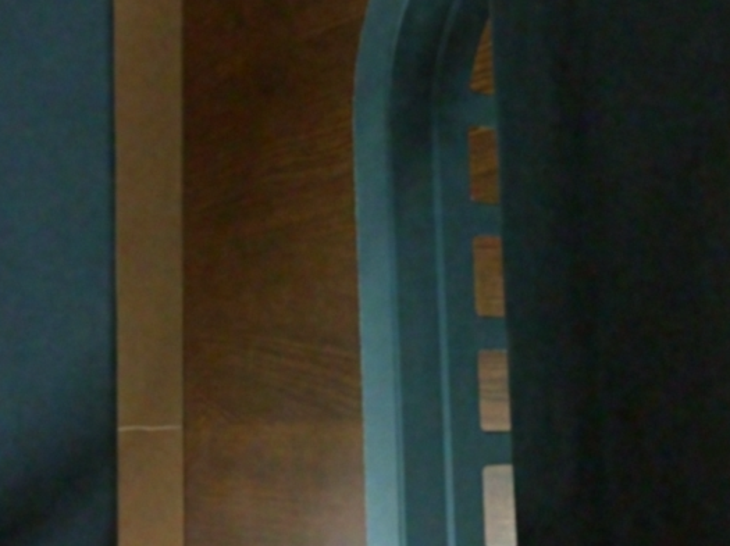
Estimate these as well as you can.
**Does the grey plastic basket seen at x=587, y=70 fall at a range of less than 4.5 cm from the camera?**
No.

